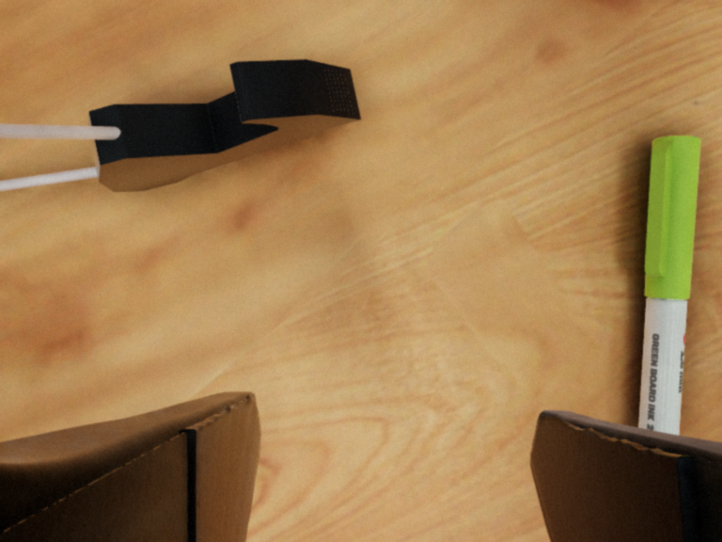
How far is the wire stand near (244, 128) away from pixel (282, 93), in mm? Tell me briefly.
Roughly 19 millimeters in a straight line.
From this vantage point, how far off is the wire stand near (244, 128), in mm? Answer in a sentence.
It's 160 millimeters away.
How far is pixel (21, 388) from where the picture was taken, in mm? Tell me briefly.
201 millimeters.
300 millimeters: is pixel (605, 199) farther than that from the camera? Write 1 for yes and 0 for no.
0
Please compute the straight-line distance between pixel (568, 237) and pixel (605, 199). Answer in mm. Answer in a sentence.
It's about 14 millimeters.
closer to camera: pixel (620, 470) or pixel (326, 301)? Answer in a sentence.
Pixel (620, 470) is closer.
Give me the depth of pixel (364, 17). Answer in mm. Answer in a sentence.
The camera is 181 millimeters from pixel (364, 17).
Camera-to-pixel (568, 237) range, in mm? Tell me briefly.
About 174 millimeters from the camera.
